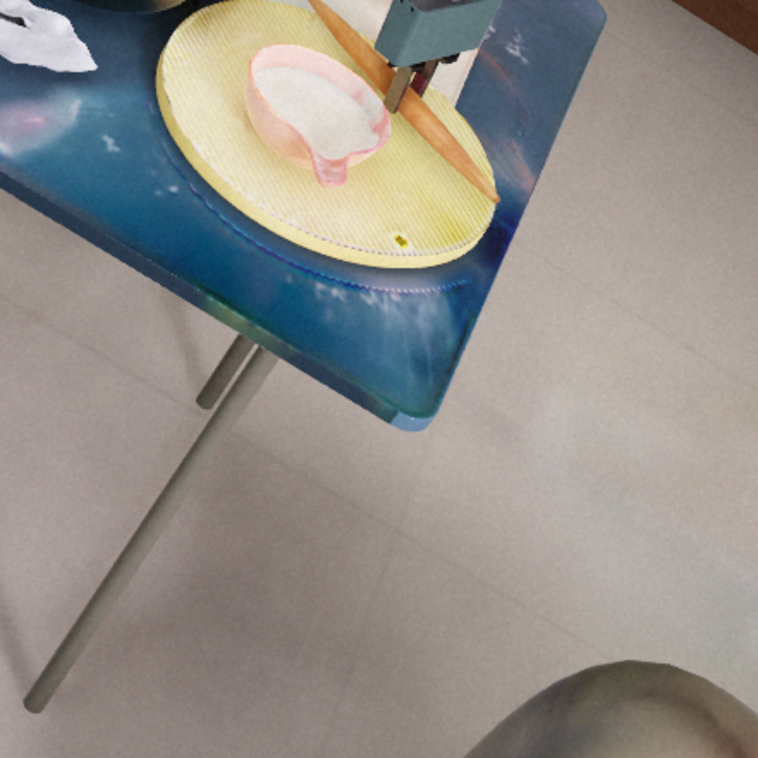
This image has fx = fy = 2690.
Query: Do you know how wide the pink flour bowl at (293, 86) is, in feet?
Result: The physical width of the pink flour bowl at (293, 86) comes out to 0.6 ft.
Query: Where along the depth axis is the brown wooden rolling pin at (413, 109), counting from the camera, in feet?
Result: The camera is separated from the brown wooden rolling pin at (413, 109) by 9.8 ft.
